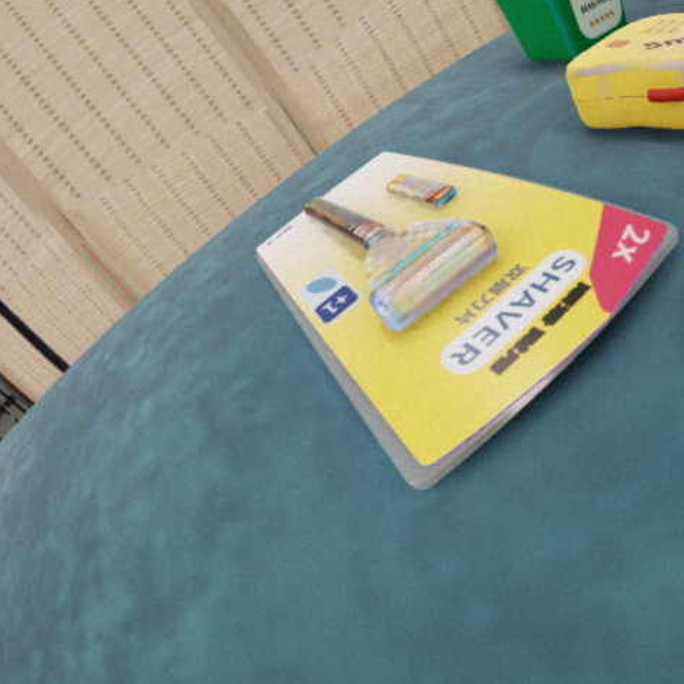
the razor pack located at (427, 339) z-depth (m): 0.120
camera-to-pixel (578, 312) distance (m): 0.096
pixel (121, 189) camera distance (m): 0.638
